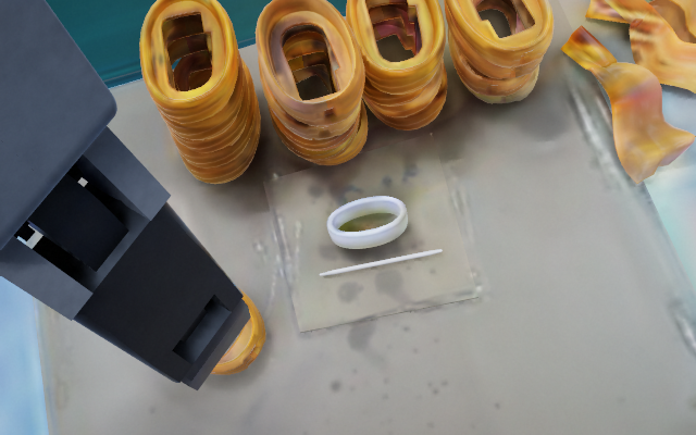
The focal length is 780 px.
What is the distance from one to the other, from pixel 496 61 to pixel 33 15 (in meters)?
0.40

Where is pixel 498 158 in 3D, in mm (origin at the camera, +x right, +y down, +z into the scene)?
(104, -41, 542)

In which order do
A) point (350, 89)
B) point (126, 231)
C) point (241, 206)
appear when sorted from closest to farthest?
1. point (126, 231)
2. point (350, 89)
3. point (241, 206)

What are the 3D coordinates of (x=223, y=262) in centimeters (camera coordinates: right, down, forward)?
(-8.5, 3.1, 53.4)

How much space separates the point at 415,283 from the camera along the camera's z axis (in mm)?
513

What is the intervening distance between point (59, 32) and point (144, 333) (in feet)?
0.41

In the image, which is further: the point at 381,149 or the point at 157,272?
the point at 381,149

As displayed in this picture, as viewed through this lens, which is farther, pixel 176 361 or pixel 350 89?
pixel 350 89

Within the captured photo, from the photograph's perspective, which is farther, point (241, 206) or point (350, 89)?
point (241, 206)

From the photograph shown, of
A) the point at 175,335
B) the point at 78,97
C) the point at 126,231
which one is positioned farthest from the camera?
the point at 175,335

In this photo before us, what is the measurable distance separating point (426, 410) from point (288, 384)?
3.48 inches

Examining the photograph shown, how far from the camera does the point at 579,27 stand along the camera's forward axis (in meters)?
0.55

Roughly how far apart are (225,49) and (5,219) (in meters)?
0.35

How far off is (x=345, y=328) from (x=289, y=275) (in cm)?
5.2

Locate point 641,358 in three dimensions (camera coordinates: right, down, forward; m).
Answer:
(0.180, 0.087, 0.483)

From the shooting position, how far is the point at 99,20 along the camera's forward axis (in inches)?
24.60

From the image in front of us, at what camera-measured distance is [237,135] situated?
0.52m

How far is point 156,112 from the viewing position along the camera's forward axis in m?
0.58

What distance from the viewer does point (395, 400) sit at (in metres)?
0.49

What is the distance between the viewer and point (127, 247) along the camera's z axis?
21.0 cm

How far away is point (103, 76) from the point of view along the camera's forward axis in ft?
1.98

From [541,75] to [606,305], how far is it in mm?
172

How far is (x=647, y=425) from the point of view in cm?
46.8
